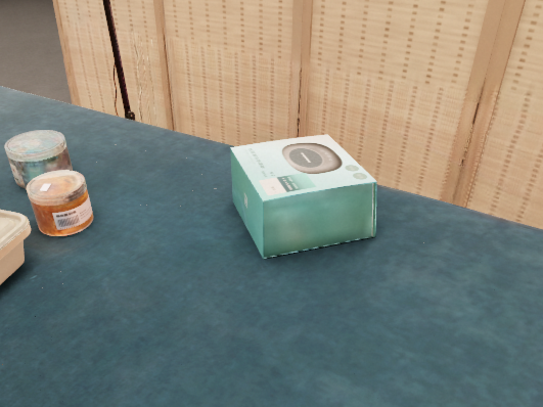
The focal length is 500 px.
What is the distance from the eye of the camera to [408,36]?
1.250 meters

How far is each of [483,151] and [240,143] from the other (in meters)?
0.770

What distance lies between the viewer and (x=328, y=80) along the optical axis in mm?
1434

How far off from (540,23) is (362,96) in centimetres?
43.9

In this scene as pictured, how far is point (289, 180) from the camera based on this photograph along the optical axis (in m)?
0.694

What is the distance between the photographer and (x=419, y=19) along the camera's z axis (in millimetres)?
1219

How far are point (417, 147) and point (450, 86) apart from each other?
175 millimetres

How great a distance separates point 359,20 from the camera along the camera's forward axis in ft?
4.296

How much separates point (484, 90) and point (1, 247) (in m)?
1.038

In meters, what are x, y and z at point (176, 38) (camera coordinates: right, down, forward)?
(-0.308, -0.517, 1.643)

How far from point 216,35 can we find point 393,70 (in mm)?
563

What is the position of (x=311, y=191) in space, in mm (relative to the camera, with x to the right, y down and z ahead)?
(51, -12, 669)

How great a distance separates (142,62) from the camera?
175.2 cm

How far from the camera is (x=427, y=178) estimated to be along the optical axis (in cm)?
135.9

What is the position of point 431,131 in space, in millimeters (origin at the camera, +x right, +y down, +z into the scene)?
(394, -173, 1304)

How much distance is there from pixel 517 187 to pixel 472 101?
0.225 metres

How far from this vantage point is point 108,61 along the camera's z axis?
1.813m

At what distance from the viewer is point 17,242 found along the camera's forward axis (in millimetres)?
632
